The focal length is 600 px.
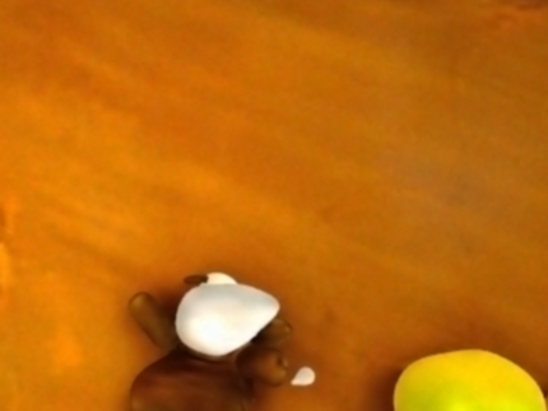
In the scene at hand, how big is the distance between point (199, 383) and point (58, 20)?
0.502 ft

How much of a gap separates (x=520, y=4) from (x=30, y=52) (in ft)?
0.656

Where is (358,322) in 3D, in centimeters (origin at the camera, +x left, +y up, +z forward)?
(-3.0, -4.2, 22.4)

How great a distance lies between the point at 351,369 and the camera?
8.63 inches

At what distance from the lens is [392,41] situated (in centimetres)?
25.4

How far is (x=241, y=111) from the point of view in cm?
23.7

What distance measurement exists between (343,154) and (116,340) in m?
0.111

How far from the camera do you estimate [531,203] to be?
0.245m

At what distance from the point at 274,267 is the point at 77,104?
9.9 centimetres

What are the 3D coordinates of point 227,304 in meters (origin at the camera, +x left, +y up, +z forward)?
(0.015, -0.031, 0.188)

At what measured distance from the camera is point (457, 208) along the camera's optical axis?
0.240 metres

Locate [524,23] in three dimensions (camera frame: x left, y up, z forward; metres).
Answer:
(-0.100, 0.074, 0.264)

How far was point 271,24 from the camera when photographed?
24.8 centimetres

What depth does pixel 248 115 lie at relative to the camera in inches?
9.34

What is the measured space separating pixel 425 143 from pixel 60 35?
0.150 metres

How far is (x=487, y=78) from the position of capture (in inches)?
10.07

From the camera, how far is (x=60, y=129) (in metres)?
0.224
